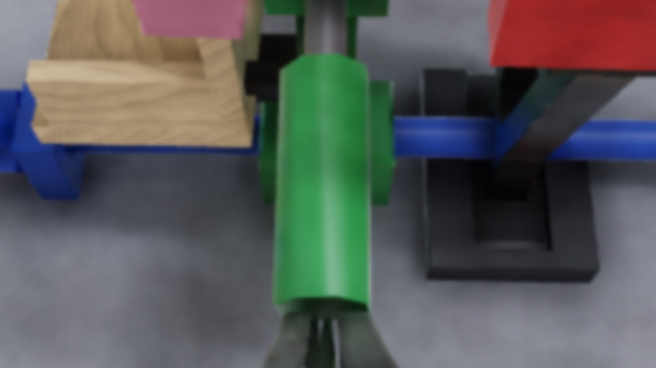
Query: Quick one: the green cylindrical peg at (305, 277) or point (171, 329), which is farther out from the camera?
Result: point (171, 329)
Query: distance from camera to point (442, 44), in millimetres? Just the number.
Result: 266
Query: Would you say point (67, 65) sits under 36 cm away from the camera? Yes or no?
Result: yes
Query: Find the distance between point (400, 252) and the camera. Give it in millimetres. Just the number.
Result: 239
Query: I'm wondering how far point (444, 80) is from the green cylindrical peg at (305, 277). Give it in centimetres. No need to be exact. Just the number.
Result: 13
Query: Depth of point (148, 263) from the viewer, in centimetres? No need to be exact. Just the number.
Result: 24
